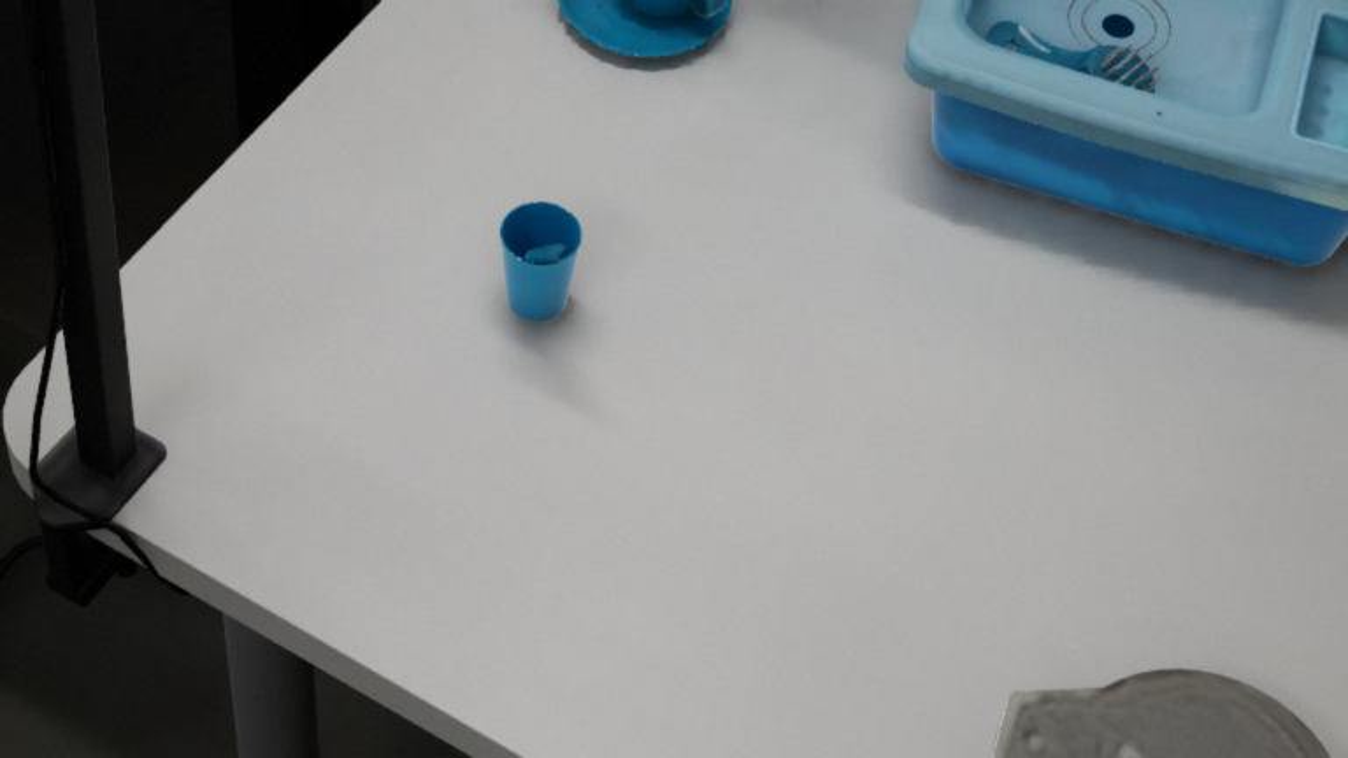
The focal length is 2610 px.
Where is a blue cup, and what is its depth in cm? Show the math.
Pixel: (525, 295)
Opposite edges: (541, 202), (541, 321)
Size in pixels = 321 − 202 = 119 px
Actual size ≈ 6.2 cm
Distance from the camera = focal length × actual size ÷ size in pixels = 2610 × 6.2 ÷ 119 = 136.0 cm
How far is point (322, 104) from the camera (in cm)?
141.5
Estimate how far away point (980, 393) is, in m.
1.33
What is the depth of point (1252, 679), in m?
1.25
